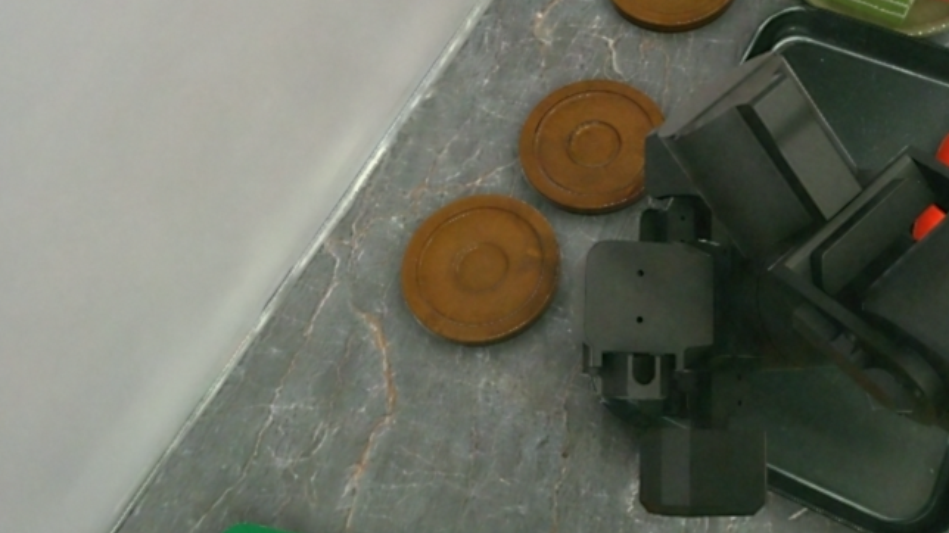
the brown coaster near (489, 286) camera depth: 691 mm
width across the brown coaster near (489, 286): 112 mm
